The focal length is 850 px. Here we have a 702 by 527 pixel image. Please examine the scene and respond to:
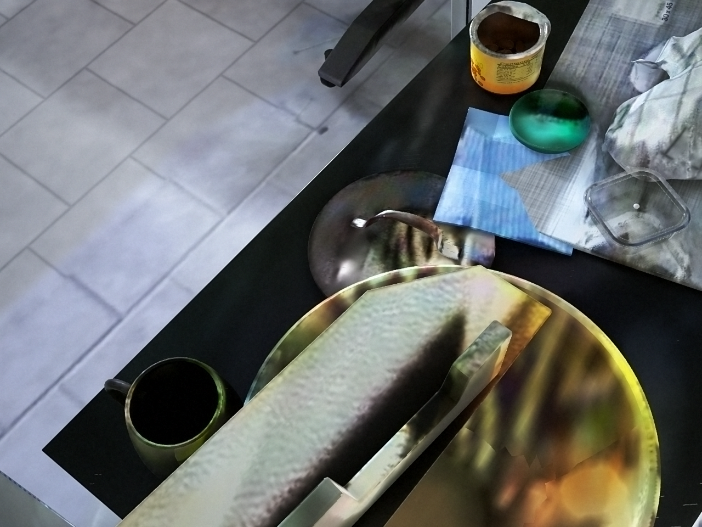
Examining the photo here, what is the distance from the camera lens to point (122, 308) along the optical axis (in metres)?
1.743

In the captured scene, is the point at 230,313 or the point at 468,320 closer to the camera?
the point at 468,320

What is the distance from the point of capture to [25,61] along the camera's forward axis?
2.157m

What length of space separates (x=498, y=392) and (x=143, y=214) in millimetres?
1302

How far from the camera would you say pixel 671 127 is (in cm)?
86.6

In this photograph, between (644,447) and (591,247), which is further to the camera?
(591,247)

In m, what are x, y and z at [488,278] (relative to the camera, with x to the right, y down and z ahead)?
(0.107, 0.012, 0.664)

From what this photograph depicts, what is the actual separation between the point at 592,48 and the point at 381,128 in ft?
0.864

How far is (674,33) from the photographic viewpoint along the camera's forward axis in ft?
3.238

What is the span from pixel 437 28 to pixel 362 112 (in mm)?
316

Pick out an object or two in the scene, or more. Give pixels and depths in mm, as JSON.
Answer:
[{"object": "small clear tub", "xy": [635, 201], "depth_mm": 839}, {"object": "blue cloth", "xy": [495, 204], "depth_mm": 876}, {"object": "green oval disc", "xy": [543, 127], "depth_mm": 926}]

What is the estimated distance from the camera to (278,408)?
0.623m

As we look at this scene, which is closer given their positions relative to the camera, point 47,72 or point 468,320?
point 468,320

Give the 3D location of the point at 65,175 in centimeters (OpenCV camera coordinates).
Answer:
(-65.1, -20.1, 194.6)

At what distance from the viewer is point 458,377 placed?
0.576 meters

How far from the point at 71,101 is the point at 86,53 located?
0.526 feet

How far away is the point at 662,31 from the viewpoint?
99.0 cm

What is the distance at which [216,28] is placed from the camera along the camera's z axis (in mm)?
2156
